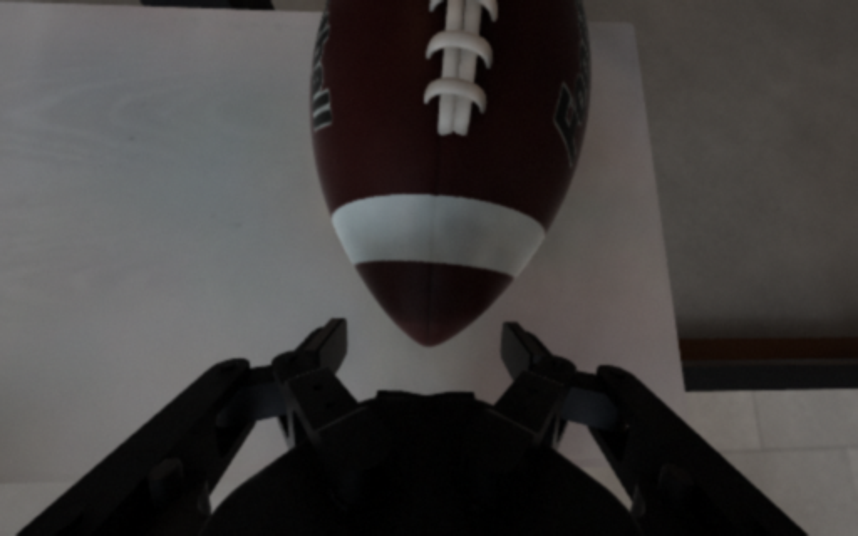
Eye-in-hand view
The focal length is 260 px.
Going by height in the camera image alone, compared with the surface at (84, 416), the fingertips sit higher.
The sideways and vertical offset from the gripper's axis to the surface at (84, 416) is 25 cm to the left and 8 cm down.
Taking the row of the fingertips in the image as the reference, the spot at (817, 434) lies below it.
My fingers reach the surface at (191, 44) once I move 22 cm to the left, 22 cm up and 14 cm forward.
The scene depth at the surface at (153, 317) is 21 cm.
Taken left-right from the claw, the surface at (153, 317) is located 21 cm to the left.
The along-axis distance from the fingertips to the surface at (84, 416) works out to 3 cm.
